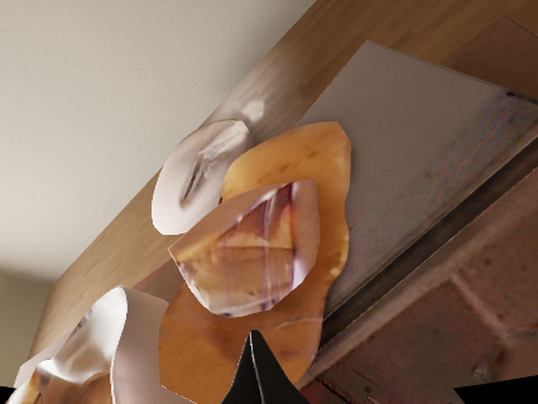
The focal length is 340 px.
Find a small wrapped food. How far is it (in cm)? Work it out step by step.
Position in the image: (226, 241)
Edges: (192, 292), (318, 208)
Apparent span = √((318 − 192)² + (292 − 208)²) = 151 px
Real span ≈ 14.6 cm
Distance = focal length × real span ÷ apparent span = 340 × 14.6 ÷ 151 = 32.9 cm
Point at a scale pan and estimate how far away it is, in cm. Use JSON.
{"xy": [433, 123], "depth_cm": 28.7}
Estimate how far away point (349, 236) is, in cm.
30.6
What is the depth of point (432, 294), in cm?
25.6
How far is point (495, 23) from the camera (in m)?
0.389
